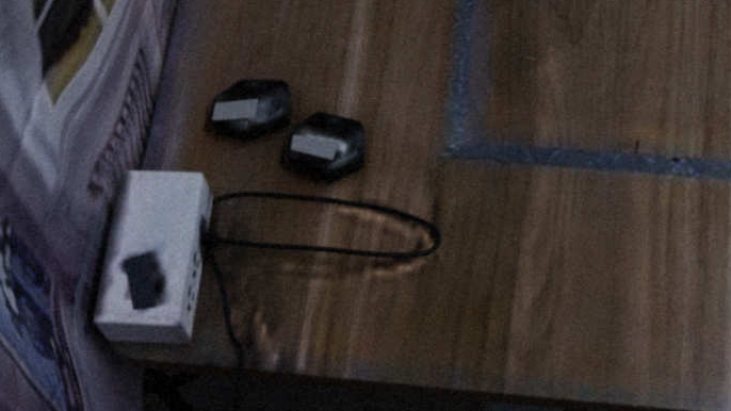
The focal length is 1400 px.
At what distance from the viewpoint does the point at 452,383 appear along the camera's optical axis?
1130 millimetres

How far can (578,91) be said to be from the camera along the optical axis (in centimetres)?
124.3

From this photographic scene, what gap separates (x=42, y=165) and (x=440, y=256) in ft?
1.13

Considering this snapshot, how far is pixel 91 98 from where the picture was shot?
3.649 feet

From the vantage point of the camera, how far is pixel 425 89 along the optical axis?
4.127 feet

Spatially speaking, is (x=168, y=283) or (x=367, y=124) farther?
(x=367, y=124)

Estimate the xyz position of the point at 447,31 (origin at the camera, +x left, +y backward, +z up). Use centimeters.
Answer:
(-7.5, -128.4, 16.0)

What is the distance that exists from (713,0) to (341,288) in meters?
0.43

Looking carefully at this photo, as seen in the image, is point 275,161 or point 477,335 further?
point 275,161

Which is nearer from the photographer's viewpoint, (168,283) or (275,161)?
(168,283)

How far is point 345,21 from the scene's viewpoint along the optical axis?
129.9 centimetres

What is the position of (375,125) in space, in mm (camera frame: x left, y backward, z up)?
(-9, -1246, 71)

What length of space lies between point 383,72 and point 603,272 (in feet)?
0.90

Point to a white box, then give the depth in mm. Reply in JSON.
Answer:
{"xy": [134, 279], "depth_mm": 1145}

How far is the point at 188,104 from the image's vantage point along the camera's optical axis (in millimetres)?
1274

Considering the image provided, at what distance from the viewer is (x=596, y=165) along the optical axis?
1207mm

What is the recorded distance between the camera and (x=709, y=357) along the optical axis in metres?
1.12

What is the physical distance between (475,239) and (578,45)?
21.4cm
